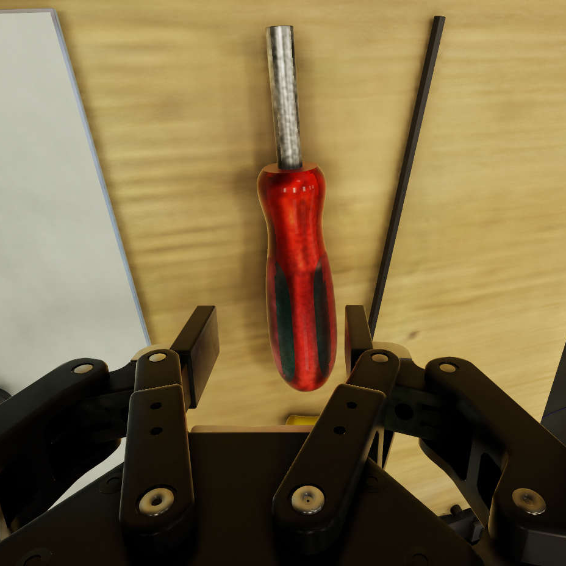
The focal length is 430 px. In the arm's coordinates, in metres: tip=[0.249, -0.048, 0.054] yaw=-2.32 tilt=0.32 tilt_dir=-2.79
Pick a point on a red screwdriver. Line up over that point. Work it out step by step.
Red screwdriver: at (296, 253)
Going straight down, the gripper lands at: (272, 301)
Offset right in the image ≈ 0.010 m
Offset up in the image ≈ 0.024 m
Image right, in the arm's axes = (cos(yaw), sin(yaw)) = (cos(-2.32), sin(-2.32)) = (-0.681, -0.732)
Image up, in the arm's axes = (-sin(yaw), cos(yaw)) = (0.732, -0.681)
Move = offset right × image right + offset up × image up = 0.010 × (-0.681, -0.732) + 0.024 × (0.732, -0.681) = (0.011, -0.024) m
New position = tip + move = (0.249, -0.048) + (0.011, -0.024) = (0.260, -0.072) m
Length of the move = √(0.011² + (-0.024)²) = 0.026 m
Lined up to begin with (within 0.02 m)? 0.026 ≥ 0.02, so no
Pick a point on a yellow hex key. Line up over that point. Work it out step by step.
Yellow hex key: at (376, 310)
Going straight down, the gripper lands at: (272, 301)
Offset right in the image ≈ 0.059 m
Offset up in the image ≈ -0.024 m
Image right, in the arm's axes = (cos(yaw), sin(yaw)) = (cos(-2.32), sin(-2.32)) = (-0.681, -0.732)
Image up, in the arm's axes = (-sin(yaw), cos(yaw)) = (0.732, -0.681)
Move = offset right × image right + offset up × image up = 0.059 × (-0.681, -0.732) + (-0.024) × (0.732, -0.681) = (-0.058, -0.027) m
New position = tip + move = (0.249, -0.048) + (-0.058, -0.027) = (0.191, -0.075) m
Length of the move = √((-0.058)² + (-0.027)²) = 0.064 m
Lined up to begin with (within 0.02 m)? 0.064 ≥ 0.02, so no
